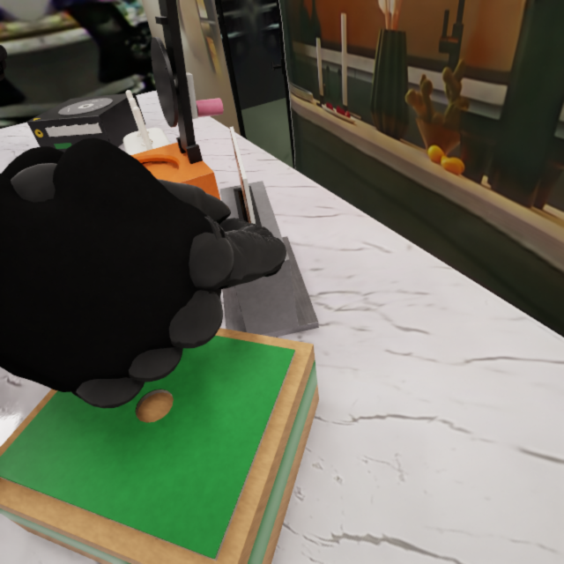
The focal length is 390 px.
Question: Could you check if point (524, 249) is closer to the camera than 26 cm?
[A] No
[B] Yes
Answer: A

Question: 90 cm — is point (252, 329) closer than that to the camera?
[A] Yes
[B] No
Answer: A

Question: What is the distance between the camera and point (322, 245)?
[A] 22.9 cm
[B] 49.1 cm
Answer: B

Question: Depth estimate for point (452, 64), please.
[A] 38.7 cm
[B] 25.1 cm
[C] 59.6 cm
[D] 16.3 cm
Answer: C

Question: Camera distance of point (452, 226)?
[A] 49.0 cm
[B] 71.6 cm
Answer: B

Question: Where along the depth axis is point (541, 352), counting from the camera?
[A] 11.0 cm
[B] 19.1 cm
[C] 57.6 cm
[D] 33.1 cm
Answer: D

